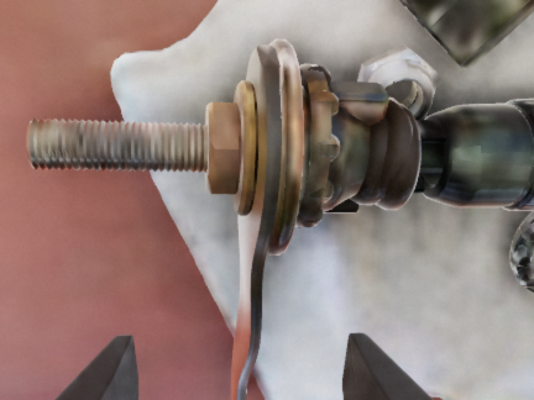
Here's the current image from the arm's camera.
end effector tip to the metal bike component at (258, 125) distance: 4.4 cm
sideways offset of the spot at (148, 303) from fingertips: 2.6 cm left
the spot at (148, 303) camera range: 16.2 cm
